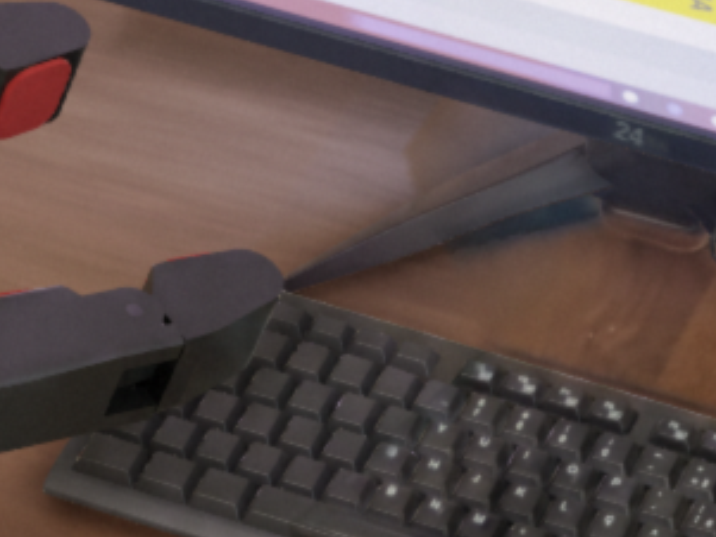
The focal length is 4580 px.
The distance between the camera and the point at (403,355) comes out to 1.9 m.
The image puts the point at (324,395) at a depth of 1.9 m.
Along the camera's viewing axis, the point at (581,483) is 1.8 m out.
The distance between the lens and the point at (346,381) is 1.9 m.
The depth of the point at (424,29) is 1.9 m.
